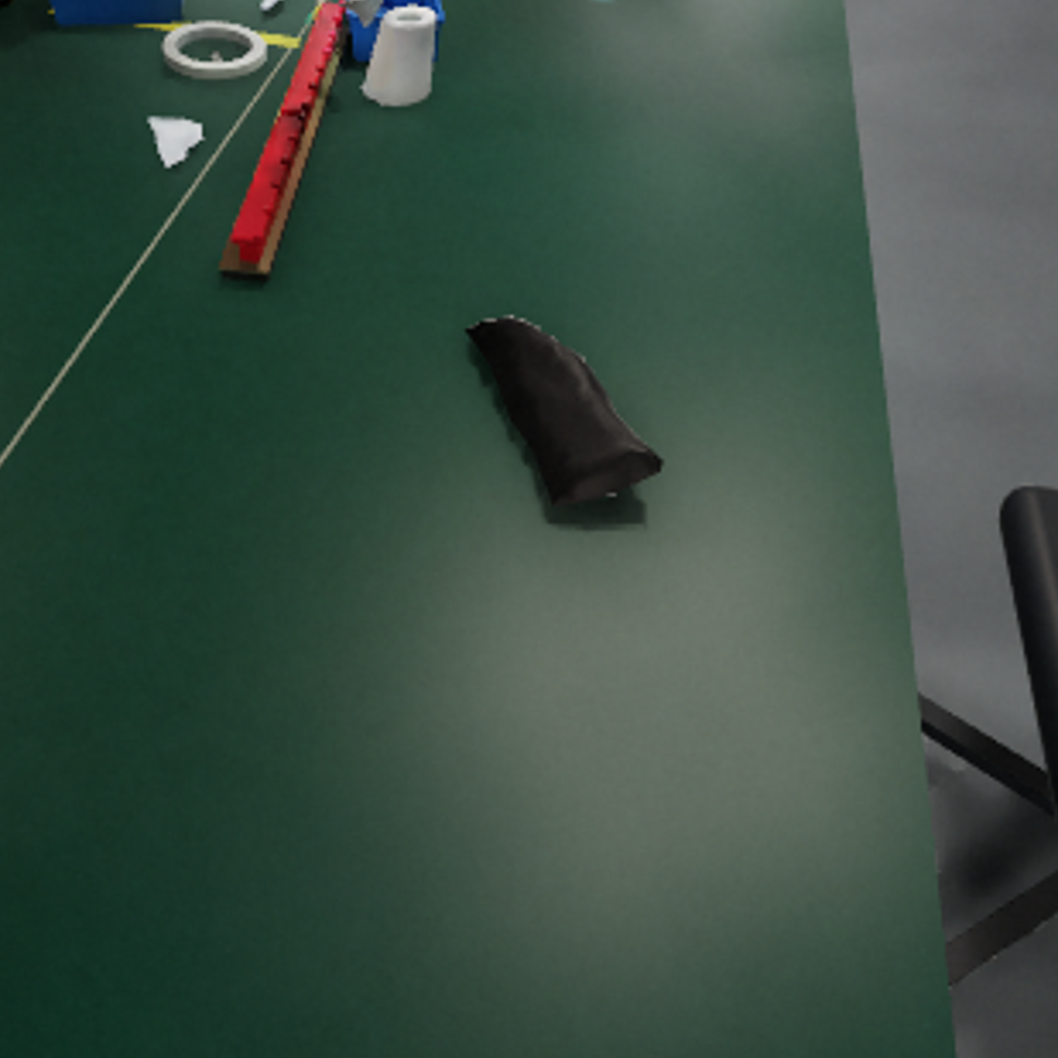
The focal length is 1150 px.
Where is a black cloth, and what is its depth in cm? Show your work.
Pixel: (539, 385)
Edge pixels: (514, 425), (598, 382)
Apparent size = √((598 − 514)² + (425 − 382)²) = 94 px
True size ≈ 6.8 cm
Depth = focal length × true size ÷ apparent size = 1150 × 6.8 ÷ 94 = 83.2 cm
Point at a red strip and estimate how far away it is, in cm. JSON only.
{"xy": [296, 145], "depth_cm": 101.4}
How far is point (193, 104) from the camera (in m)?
1.109
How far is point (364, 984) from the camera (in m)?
0.547
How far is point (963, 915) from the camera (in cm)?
136.3
